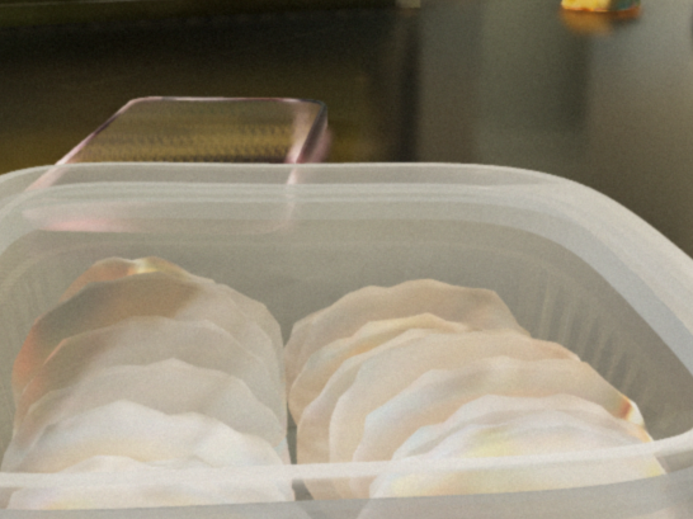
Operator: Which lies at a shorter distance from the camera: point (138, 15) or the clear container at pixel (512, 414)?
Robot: clear container at pixel (512, 414)
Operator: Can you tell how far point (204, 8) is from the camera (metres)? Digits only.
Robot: 0.817
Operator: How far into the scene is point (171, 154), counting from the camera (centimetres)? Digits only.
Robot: 43.0
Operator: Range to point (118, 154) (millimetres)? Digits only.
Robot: 430
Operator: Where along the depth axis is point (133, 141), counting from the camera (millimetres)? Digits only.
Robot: 448
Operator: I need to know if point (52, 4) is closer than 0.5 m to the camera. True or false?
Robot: false
